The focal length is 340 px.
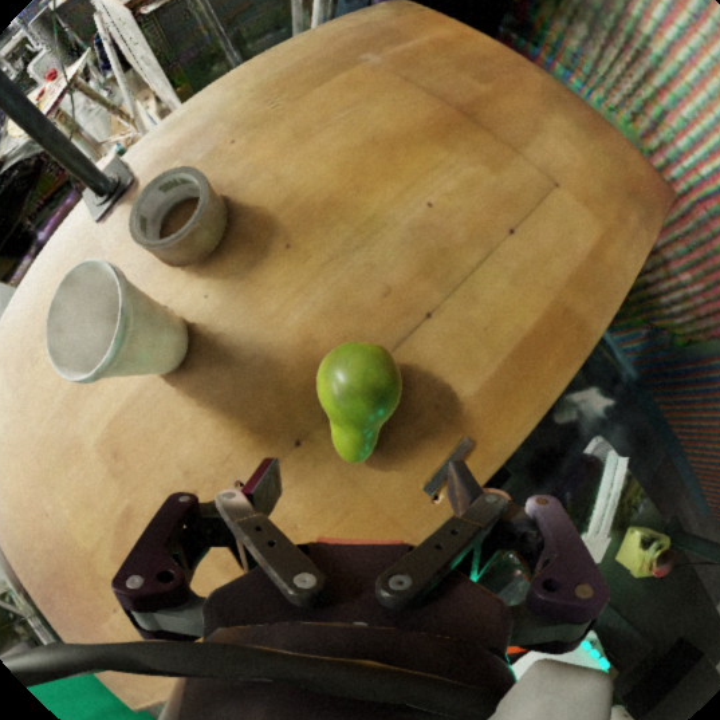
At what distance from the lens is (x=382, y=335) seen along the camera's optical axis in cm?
28.8

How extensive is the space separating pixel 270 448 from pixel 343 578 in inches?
8.38

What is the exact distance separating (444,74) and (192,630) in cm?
54.9

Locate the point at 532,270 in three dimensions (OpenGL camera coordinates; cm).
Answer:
(16.9, 8.7, -29.1)

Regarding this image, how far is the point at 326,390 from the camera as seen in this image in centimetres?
23.3

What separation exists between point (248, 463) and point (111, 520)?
0.201 m

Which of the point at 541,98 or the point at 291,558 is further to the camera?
the point at 541,98

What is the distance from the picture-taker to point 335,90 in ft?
1.061

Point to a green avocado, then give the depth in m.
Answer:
(372, 388), 0.222 m

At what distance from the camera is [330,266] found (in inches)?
11.68

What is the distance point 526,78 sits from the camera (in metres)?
0.322

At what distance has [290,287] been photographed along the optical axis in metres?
0.296

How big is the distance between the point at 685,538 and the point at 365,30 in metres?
0.943

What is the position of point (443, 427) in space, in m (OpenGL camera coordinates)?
(0.071, -0.058, -0.278)

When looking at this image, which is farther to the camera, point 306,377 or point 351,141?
point 351,141

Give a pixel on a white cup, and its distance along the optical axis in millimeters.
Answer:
[86,321], 217 millimeters

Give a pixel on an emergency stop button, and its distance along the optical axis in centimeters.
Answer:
(640, 551), 29.0 centimeters

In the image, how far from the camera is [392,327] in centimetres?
28.9

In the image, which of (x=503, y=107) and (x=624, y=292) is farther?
(x=503, y=107)

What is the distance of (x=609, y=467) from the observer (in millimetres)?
349
